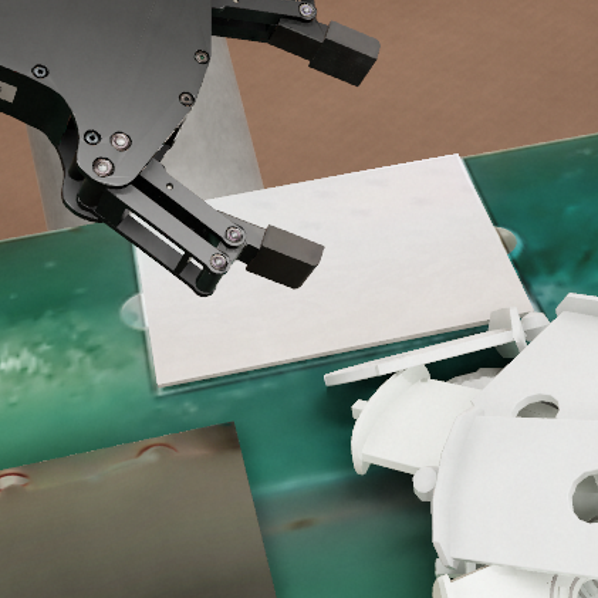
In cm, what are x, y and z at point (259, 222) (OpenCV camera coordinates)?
(-2.0, -3.9, 77.0)

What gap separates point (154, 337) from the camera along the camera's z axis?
0.707 meters

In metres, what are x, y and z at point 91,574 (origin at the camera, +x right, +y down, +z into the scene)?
(-0.079, 0.105, 0.600)

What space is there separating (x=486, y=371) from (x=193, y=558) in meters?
0.146

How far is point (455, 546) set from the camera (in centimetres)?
55.4

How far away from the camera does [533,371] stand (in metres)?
0.608

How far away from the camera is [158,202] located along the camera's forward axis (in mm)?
449

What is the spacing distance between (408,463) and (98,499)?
0.424 ft

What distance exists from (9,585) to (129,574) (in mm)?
46

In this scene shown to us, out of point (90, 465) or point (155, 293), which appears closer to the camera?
point (90, 465)

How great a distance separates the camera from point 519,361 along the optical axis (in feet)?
2.019

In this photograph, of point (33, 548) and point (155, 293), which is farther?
point (155, 293)

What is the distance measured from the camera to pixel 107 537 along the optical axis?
0.614 metres

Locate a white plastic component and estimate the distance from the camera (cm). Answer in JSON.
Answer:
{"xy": [499, 483], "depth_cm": 55.5}

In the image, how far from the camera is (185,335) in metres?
0.706

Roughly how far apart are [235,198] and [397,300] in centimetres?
12.2

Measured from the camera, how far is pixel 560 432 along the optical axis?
1.806 feet
